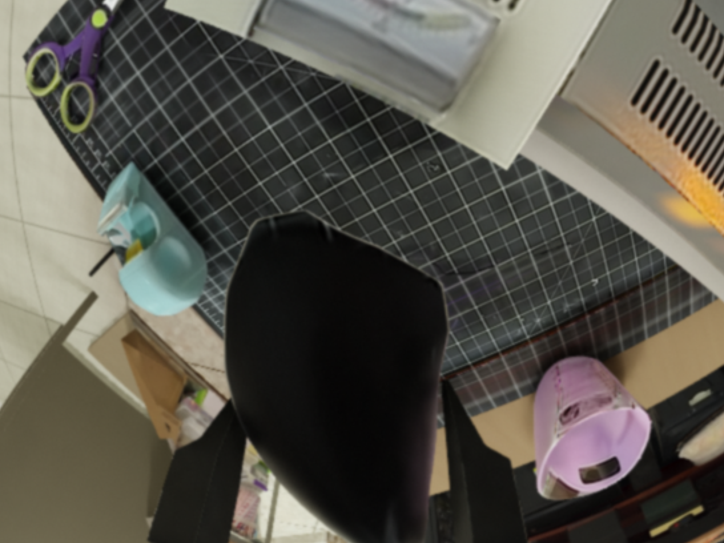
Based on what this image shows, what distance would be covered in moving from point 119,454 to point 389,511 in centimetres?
169.2

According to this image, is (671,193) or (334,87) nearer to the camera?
(671,193)

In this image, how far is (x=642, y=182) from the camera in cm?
13.1

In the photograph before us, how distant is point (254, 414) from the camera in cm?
9.9

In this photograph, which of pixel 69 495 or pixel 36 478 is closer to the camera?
pixel 36 478

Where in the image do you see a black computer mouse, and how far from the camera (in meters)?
(300, 399), 0.089 meters

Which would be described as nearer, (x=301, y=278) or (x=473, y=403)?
(x=301, y=278)

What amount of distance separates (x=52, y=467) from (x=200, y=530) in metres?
1.550

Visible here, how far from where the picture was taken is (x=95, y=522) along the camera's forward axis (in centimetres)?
107.5

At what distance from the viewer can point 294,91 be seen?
0.212 metres

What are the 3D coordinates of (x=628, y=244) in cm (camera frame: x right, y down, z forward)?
(19.0, -1.8, 25.5)

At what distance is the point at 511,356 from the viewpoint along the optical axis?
31.4 centimetres

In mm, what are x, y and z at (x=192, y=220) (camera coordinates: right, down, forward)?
(-111, -33, 258)

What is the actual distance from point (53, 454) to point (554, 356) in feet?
5.124

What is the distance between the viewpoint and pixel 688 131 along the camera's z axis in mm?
109

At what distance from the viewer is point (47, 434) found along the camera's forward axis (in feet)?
3.612

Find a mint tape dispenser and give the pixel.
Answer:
(156,232)

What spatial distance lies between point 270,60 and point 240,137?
49 mm

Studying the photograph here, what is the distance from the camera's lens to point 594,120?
0.365 feet

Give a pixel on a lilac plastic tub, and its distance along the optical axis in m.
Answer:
(599, 451), 0.334 m
